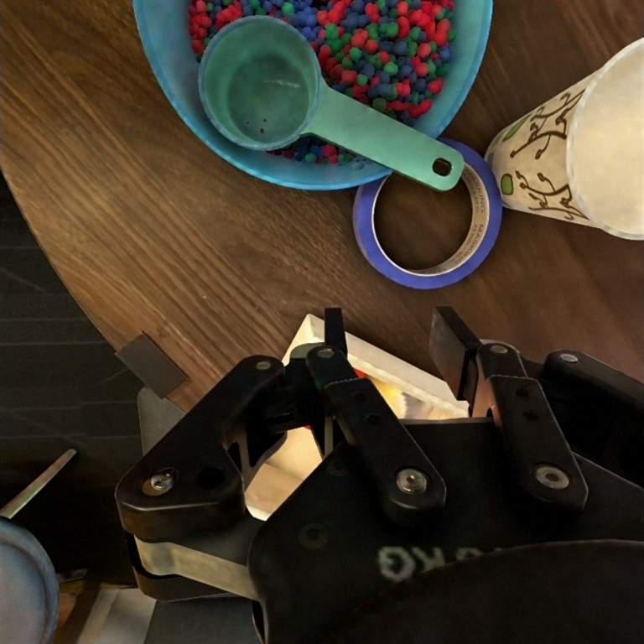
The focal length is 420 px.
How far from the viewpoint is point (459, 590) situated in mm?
41

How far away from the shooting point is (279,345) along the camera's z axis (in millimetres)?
314

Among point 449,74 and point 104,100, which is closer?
point 449,74

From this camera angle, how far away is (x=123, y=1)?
25.0 cm

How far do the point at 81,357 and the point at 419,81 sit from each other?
1431 millimetres

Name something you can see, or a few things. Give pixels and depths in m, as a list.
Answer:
- blue tape roll [452,272]: 0.288 m
- teal measuring scoop [275,59]: 0.231 m

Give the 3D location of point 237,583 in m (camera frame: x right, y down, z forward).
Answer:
(-0.015, 0.048, 0.076)

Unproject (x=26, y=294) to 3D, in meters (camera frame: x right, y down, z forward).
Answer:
(-0.919, -0.085, 1.300)

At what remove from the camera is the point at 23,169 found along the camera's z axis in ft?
0.880

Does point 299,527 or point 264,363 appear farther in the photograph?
point 264,363

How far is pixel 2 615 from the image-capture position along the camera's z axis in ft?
3.414

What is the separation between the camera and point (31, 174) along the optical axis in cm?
26.9

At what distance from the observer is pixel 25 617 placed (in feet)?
3.444

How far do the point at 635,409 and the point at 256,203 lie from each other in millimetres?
244

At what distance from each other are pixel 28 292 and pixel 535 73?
1.466 meters

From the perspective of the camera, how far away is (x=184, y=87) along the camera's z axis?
21.9cm

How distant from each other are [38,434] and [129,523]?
5.480 feet

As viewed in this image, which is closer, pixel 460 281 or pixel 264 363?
pixel 264 363
